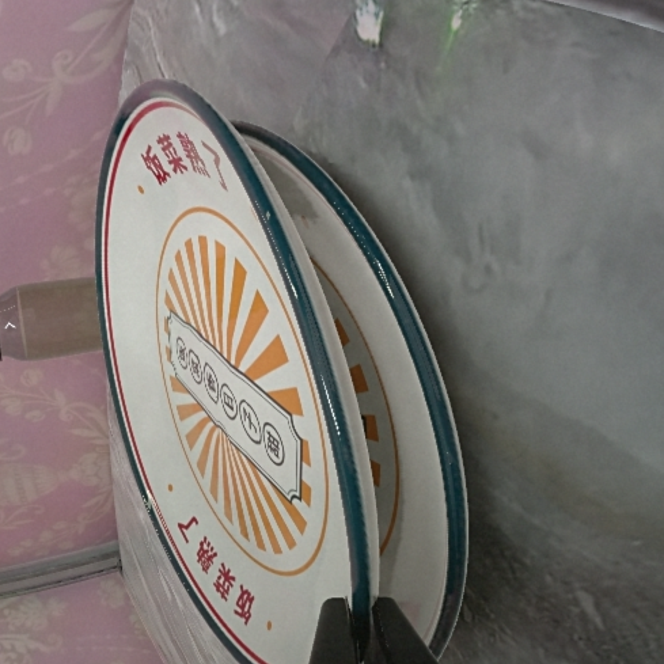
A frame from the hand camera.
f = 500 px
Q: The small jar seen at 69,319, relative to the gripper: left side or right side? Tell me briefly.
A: Left, that's it.
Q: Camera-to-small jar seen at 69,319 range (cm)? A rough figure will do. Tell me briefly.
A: Around 27 cm.
